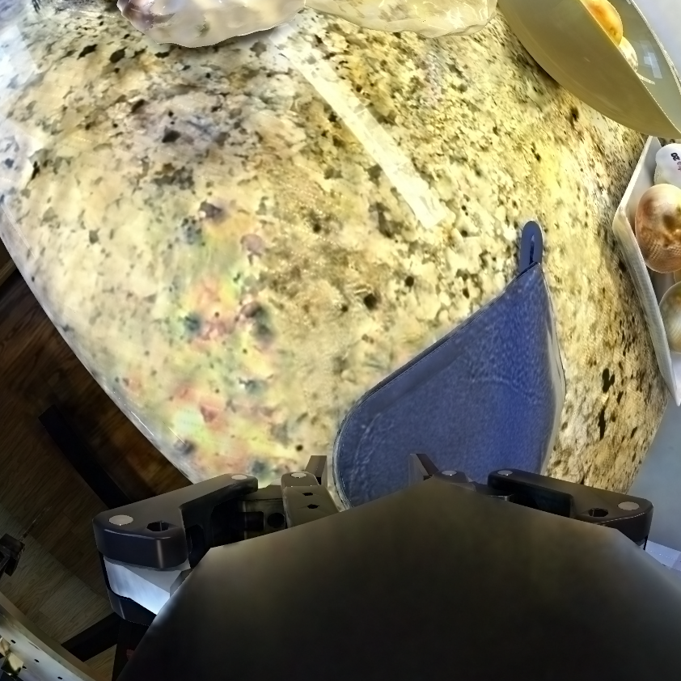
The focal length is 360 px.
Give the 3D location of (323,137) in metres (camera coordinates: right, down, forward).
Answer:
(-0.010, -0.108, 0.173)

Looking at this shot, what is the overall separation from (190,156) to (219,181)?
20 millimetres

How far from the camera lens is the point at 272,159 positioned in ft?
0.538

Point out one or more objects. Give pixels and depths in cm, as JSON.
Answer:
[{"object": "round orange-brown food", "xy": [670, 234], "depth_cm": 22.8}]

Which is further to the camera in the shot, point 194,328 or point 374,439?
point 374,439

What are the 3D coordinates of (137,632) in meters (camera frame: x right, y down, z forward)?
(-0.403, 0.572, 0.476)

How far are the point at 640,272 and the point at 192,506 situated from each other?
380mm

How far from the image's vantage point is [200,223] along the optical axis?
15.3 centimetres

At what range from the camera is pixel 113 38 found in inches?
4.98

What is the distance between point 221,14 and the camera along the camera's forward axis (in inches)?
4.82

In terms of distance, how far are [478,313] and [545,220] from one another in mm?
108

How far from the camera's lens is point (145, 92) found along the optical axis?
0.138 metres

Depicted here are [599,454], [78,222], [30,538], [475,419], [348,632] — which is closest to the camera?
[348,632]

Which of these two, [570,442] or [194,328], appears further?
[570,442]

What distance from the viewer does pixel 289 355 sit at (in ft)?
0.556

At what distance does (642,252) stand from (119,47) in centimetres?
46.0

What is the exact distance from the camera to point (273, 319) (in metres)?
0.166

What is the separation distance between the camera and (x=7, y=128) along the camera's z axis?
11.0cm
